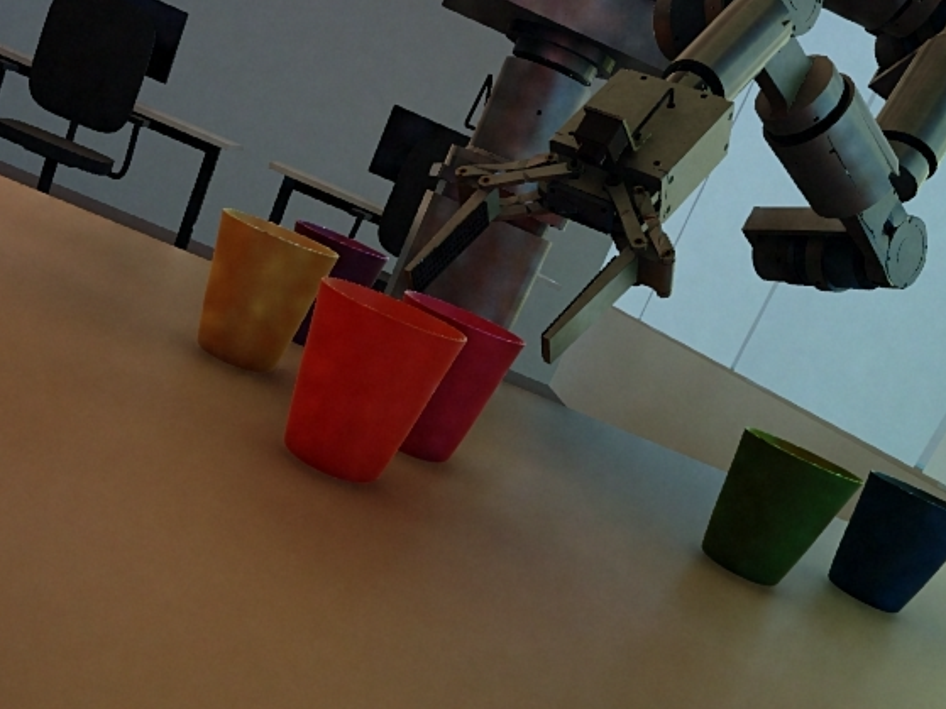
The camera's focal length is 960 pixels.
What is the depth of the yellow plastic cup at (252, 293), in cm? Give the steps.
Real size ~ 6.4 cm
Edges: (208, 276), (305, 315)
Size in pixels = sqrt((305 - 208)**2 + (315 - 276)**2) = 105 px
Distance from the camera = focal length * real size / size in pixels = 960 * 6.4 / 105 = 58.5 cm
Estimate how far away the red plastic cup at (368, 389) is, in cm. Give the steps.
Real size ~ 6.3 cm
Edges: (301, 362), (422, 411)
Size in pixels = sqrt((422 - 301)**2 + (411 - 362)**2) = 131 px
Distance from the camera = focal length * real size / size in pixels = 960 * 6.3 / 131 = 46.2 cm
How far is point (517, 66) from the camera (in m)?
1.011
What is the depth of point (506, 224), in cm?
102.4
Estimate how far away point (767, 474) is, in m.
0.594
